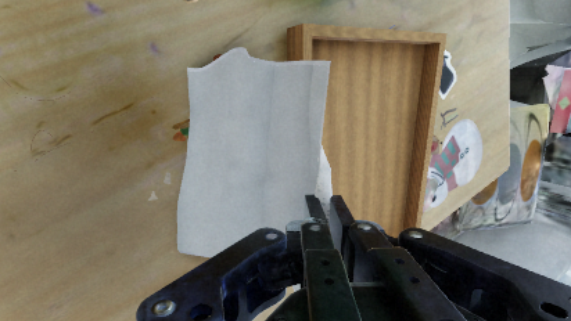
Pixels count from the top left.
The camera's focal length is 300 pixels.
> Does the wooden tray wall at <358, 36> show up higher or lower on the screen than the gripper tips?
higher
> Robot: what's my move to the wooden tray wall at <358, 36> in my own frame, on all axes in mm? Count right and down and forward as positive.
41, -103, 112
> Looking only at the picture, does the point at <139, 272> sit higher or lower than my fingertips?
lower
